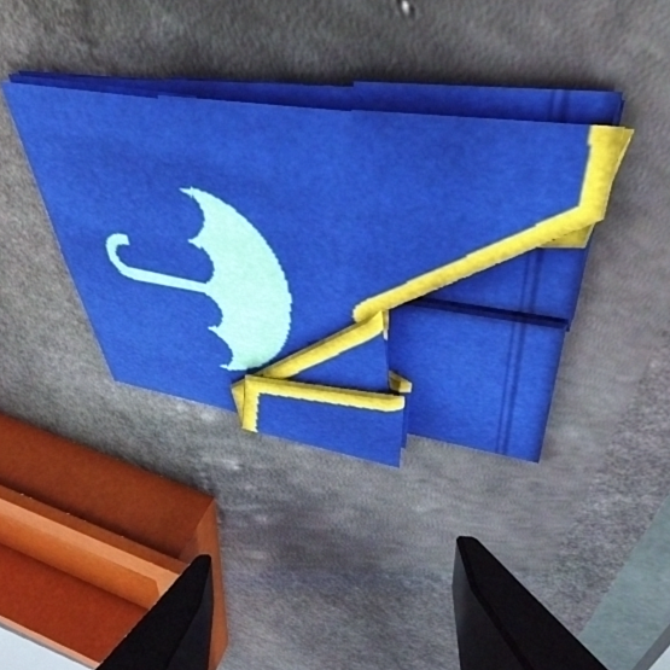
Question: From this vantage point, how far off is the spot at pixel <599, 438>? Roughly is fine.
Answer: Around 27cm

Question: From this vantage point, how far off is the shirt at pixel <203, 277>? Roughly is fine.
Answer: Around 26cm

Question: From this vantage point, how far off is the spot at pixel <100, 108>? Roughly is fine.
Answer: Around 23cm

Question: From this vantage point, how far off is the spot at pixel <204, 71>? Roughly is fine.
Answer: Around 22cm

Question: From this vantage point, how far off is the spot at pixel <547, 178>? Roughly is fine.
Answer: Around 19cm

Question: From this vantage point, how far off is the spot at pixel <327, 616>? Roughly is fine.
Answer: Around 48cm

